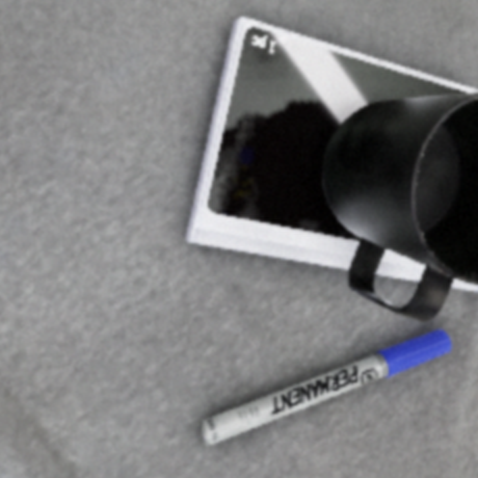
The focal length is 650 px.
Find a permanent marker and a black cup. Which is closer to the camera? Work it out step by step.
Permanent marker: at (248, 412), depth ≈ 36.9 cm
Black cup: at (391, 186), depth ≈ 27.9 cm
Compare the depths: 27.9 < 36.9
Closer to the camera: black cup
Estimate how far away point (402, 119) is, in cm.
29.4
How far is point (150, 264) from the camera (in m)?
0.354
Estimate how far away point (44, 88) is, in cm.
32.6
